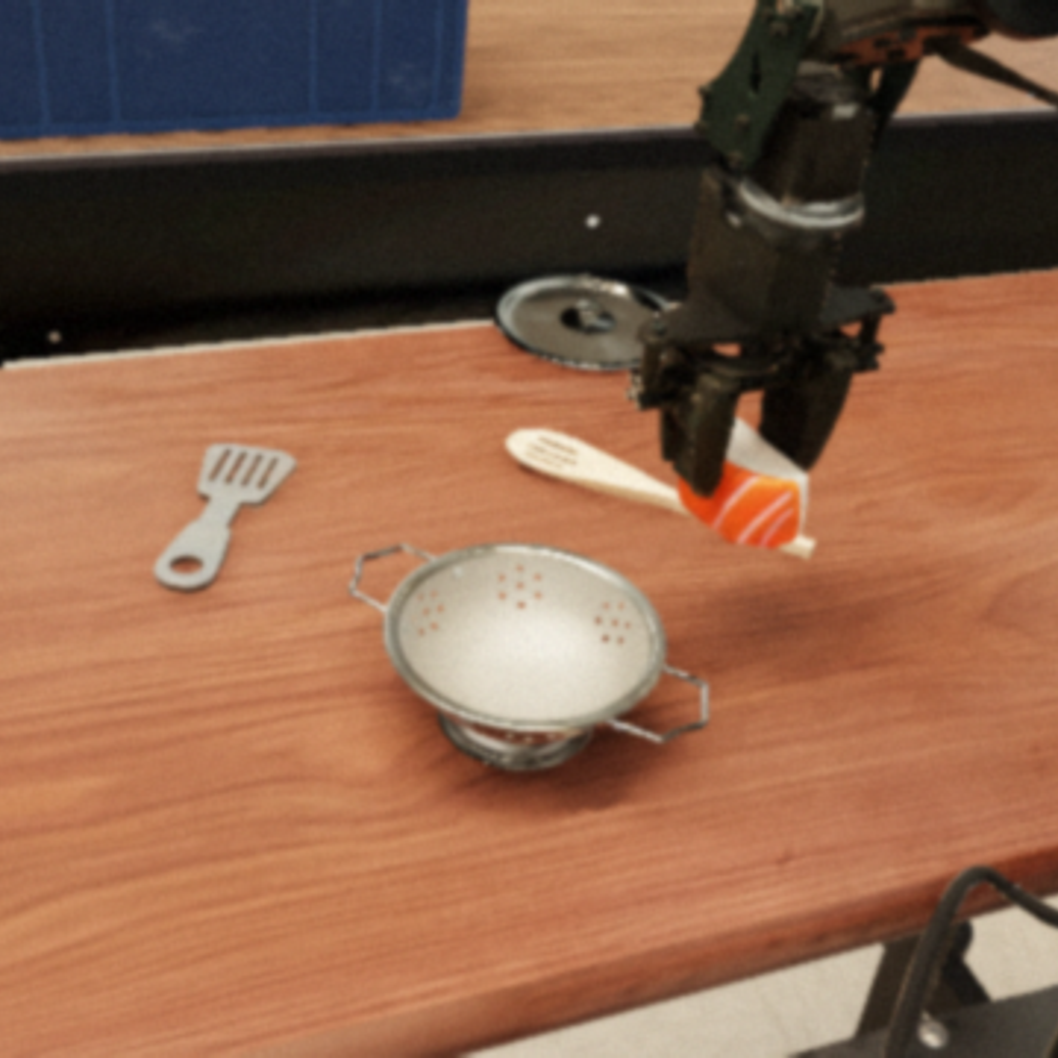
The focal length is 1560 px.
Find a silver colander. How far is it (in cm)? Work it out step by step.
Pixel: (548, 686)
Endpoints: (529, 544), (529, 769)
Size in the image = 769 - 544 = 225 px
Physical size ≈ 8.4 cm
Depth = focal length · physical size / size in the image = 1560 · 8.4 / 225 = 58.2 cm
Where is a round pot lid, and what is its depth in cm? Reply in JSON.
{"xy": [536, 321], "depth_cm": 79.3}
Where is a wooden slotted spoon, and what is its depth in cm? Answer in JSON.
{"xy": [595, 465], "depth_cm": 68.7}
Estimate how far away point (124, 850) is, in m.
0.489
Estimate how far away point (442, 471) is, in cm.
67.8
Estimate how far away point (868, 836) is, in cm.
52.9
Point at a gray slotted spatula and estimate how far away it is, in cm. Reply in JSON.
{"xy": [195, 542], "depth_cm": 61.3}
